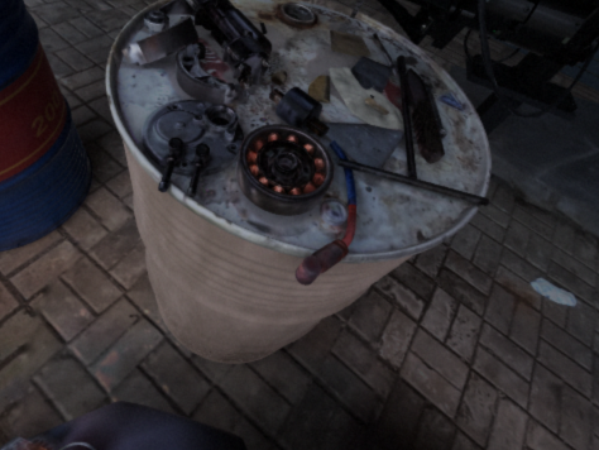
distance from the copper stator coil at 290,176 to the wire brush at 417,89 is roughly 31.7 cm
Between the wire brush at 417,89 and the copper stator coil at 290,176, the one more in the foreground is the copper stator coil.
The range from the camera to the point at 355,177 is 41.8 cm.
